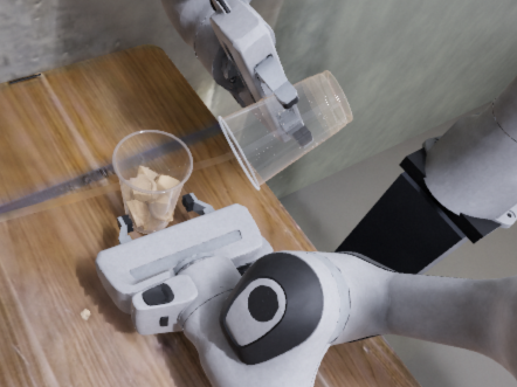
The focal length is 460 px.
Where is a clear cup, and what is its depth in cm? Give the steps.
Pixel: (267, 130)
Edge pixels: (234, 155), (346, 99)
Size in the image = sqrt((346 - 234)^2 + (155 - 99)^2) = 125 px
True size: about 12.5 cm
Distance from the camera = focal length * true size / size in the image = 460 * 12.5 / 125 = 46.0 cm
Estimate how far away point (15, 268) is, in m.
0.578
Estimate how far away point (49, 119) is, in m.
0.700
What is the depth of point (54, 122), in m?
0.699
